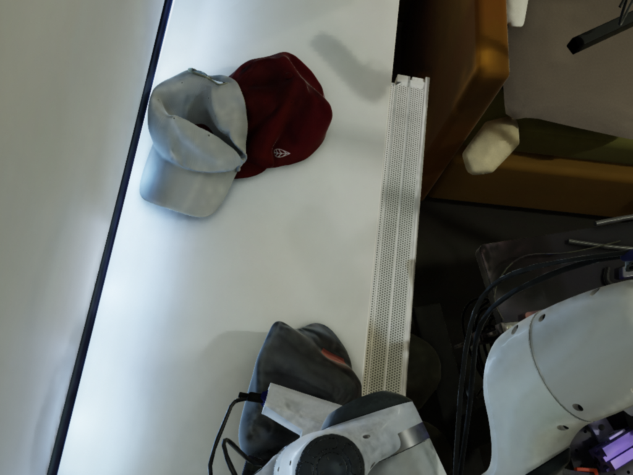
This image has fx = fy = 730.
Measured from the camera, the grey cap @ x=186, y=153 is 1.21 meters away.
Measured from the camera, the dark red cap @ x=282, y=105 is 1.21 meters away.
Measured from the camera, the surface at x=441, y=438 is 1.80 meters away.
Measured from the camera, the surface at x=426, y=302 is 2.07 meters away.
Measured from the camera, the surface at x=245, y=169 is 1.27 meters away.
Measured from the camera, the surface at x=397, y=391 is 1.34 meters away.
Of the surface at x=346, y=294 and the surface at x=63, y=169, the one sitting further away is the surface at x=346, y=294.
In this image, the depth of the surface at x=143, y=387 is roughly 1.12 meters.
